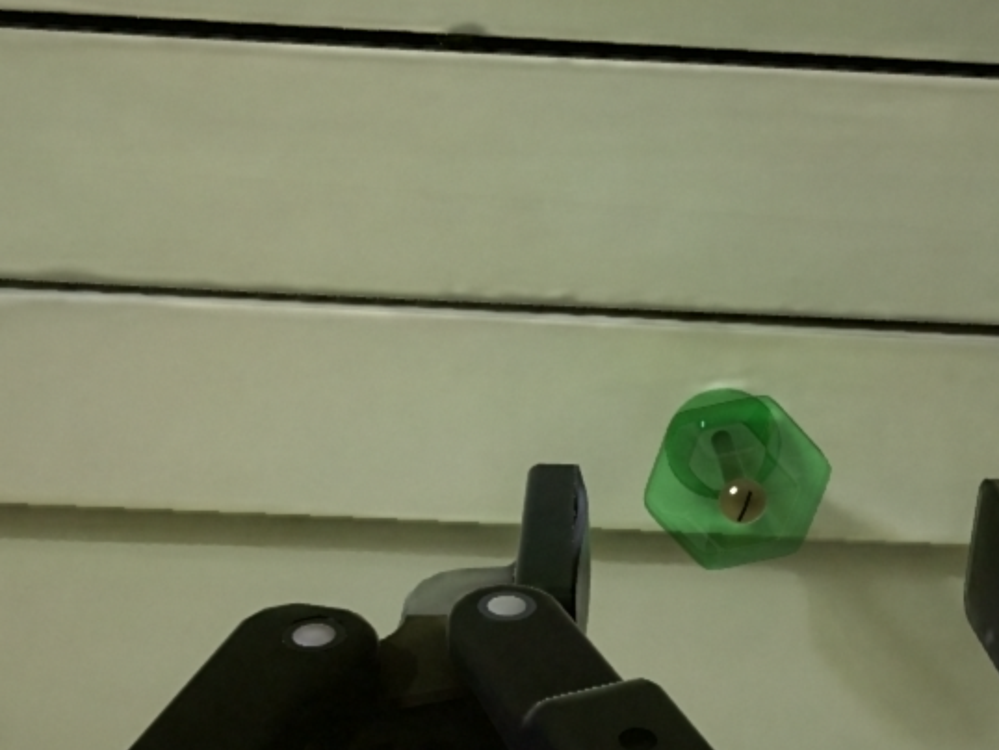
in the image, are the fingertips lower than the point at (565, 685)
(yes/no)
No.

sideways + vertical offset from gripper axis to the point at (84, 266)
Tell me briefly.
11.8 cm left and 2.4 cm up in the gripper's frame.

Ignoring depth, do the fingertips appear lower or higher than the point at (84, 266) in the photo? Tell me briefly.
The fingertips are lower in the photo.

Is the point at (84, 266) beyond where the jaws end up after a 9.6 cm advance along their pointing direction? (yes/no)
No

